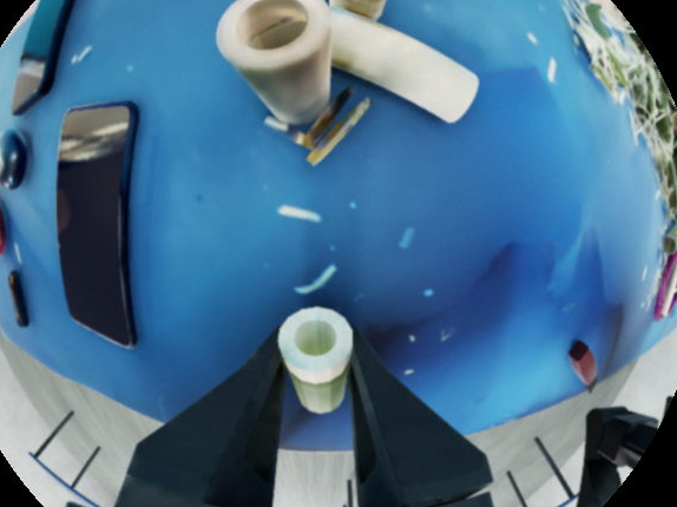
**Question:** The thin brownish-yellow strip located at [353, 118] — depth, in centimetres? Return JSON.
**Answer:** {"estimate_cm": 10.3}

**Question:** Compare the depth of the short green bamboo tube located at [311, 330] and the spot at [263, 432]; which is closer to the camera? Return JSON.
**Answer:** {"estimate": "spot at [263, 432]"}

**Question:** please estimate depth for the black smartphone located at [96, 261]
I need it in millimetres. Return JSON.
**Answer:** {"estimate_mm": 111}

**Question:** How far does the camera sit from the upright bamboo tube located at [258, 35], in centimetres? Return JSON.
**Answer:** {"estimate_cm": 5.4}

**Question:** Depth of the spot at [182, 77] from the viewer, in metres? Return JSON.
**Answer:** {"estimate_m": 0.094}

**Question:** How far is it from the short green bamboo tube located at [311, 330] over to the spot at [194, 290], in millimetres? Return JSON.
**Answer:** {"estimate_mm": 72}

